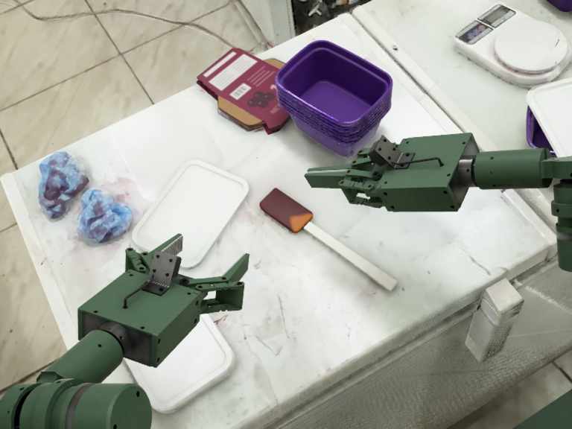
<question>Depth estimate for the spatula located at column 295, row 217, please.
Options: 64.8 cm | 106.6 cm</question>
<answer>106.6 cm</answer>
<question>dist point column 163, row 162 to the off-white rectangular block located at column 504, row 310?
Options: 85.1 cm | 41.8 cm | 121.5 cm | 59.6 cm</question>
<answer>59.6 cm</answer>
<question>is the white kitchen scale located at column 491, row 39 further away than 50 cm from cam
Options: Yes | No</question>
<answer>Yes</answer>
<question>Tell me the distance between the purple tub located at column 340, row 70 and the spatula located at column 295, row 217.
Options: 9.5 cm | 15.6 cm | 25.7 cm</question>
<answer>25.7 cm</answer>
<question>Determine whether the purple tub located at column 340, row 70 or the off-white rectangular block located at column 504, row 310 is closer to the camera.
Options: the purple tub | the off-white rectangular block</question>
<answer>the off-white rectangular block</answer>
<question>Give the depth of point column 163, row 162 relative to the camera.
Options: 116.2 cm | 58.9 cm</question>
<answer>116.2 cm</answer>
